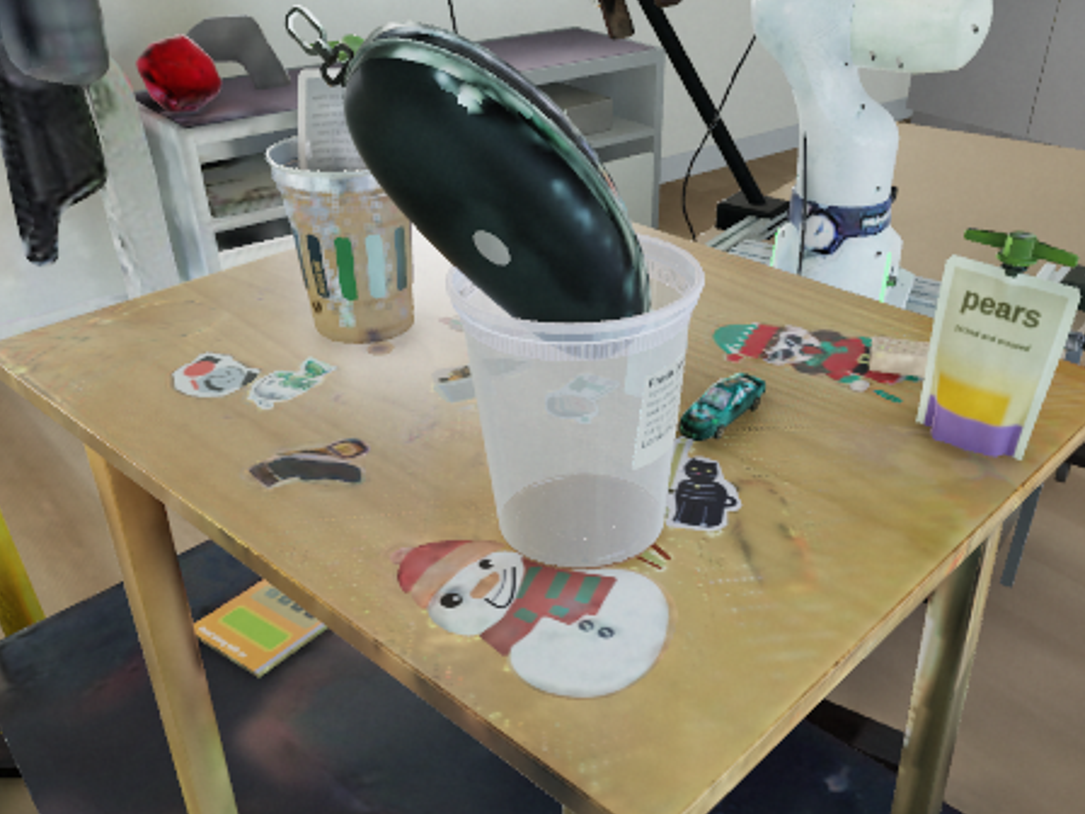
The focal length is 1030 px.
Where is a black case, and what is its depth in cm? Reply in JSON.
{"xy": [519, 233], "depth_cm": 41.0}
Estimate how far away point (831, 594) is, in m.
0.51
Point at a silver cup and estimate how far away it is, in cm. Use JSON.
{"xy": [330, 243], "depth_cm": 67.4}
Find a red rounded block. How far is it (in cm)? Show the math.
Position in the image: (187, 71)
Endpoints: (152, 98), (203, 48)
Apparent size = √((203 − 152)² + (98 − 48)²) = 71 px
Actual size ≈ 16.4 cm
Distance = focal length × actual size ÷ apparent size = 1030 × 16.4 ÷ 71 = 237.9 cm
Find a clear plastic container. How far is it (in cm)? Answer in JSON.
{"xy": [555, 478], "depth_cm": 47.9}
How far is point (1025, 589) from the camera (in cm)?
199.1
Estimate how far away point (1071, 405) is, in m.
0.67
